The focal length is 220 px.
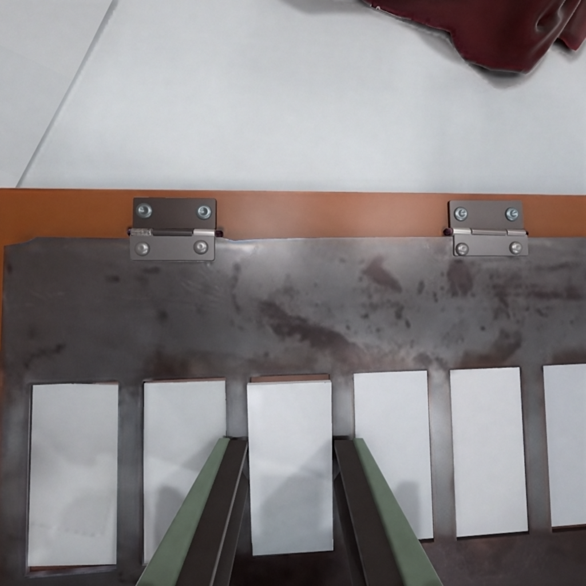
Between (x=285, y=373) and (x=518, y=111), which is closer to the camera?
(x=285, y=373)

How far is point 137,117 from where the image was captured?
0.116 metres

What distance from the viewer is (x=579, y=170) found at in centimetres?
12.9

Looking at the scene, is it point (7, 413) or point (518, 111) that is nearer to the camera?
point (7, 413)

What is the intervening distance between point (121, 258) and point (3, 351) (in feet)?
0.198

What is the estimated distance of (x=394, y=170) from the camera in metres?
0.123

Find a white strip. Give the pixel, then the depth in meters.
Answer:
(498, 408), 0.105 meters

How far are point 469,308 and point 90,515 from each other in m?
0.189

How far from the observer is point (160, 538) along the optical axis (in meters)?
0.095

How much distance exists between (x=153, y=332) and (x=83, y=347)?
1.15 inches

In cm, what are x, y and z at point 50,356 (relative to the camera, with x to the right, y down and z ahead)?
(-10.2, 2.7, 9.4)

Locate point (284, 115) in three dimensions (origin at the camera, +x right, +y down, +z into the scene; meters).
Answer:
(-0.004, -0.095, 0.120)

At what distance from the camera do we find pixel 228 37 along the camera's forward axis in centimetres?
12.0

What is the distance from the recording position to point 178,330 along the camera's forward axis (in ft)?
0.320

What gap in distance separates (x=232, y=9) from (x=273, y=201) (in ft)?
0.373

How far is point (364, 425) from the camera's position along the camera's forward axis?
10.1cm

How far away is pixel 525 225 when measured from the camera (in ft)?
0.364

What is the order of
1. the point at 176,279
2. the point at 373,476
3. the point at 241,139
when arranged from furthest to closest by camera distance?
1. the point at 241,139
2. the point at 176,279
3. the point at 373,476
